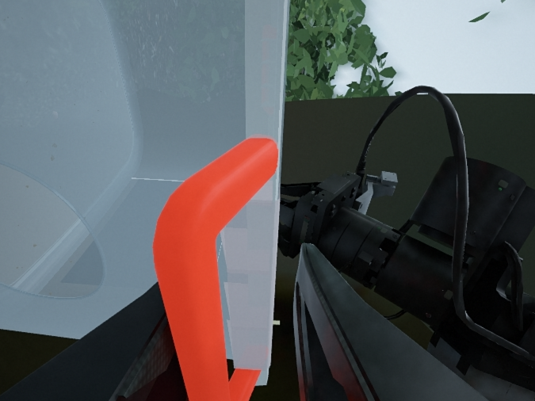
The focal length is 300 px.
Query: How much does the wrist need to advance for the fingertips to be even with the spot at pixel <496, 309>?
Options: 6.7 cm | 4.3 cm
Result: 6.7 cm
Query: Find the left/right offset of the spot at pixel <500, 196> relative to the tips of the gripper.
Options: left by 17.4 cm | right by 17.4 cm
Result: right by 17.4 cm
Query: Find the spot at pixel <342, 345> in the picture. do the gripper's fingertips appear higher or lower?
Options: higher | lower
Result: higher
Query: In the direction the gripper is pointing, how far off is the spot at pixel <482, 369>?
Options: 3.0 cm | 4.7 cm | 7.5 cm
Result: 4.7 cm
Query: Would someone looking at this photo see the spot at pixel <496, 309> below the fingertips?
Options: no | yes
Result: yes
